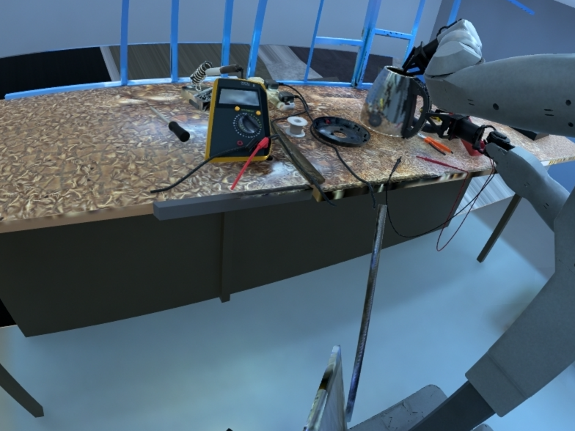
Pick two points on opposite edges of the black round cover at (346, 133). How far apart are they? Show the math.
Actual size ≈ 16.5 cm
Endpoints: (312, 122), (368, 141)
Size in pixels = √((368 - 312)² + (141 - 122)²) = 59 px
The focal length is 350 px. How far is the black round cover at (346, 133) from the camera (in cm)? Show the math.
Depth = focal length · actual size / size in pixels = 350 · 16.5 / 59 = 97.9 cm
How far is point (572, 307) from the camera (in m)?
0.52
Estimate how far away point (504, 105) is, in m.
0.44
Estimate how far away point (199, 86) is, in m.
1.01
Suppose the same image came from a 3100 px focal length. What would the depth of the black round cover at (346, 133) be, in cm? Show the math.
Depth = focal length · actual size / size in pixels = 3100 · 16.5 / 59 = 866.9 cm
